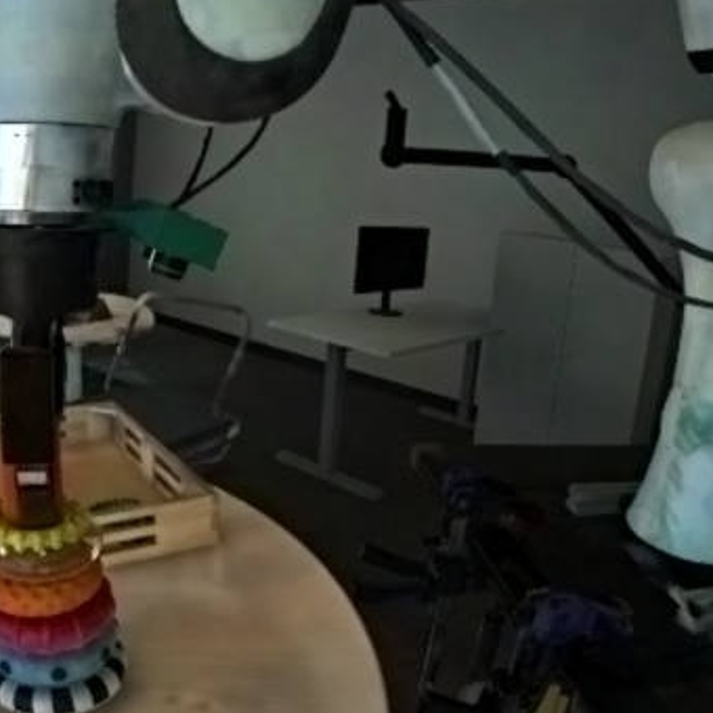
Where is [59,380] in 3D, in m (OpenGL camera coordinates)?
(-0.164, -0.013, -0.371)

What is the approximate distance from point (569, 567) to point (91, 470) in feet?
1.75

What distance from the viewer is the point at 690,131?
580 mm

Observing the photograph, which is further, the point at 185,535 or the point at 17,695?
the point at 185,535

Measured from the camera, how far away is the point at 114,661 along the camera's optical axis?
435 mm

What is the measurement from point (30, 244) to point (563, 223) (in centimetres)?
27.3

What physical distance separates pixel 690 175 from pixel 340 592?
47.9cm

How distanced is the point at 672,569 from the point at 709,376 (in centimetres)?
19.3

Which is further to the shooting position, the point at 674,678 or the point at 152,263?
the point at 674,678

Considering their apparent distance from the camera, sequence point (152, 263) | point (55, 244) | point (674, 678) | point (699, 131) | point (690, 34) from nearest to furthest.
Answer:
point (55, 244), point (152, 263), point (674, 678), point (690, 34), point (699, 131)

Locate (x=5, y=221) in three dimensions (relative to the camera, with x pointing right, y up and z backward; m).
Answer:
(-0.185, 0.072, -0.341)

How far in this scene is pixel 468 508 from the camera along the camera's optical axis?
2.224 ft

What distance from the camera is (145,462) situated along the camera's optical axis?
2.508 ft

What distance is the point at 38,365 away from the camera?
0.33 m

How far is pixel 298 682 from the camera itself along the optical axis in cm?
47.5

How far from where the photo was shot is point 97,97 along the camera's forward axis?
1.119ft

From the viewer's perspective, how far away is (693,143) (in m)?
0.57
